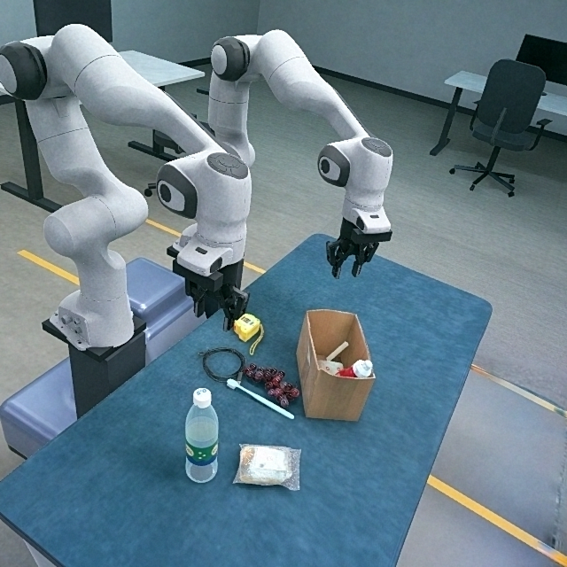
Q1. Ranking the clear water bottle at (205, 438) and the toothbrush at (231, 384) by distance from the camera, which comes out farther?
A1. the toothbrush

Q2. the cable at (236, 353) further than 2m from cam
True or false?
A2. false

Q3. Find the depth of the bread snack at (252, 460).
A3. about 1.06m

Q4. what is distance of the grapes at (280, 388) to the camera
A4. about 1.28m

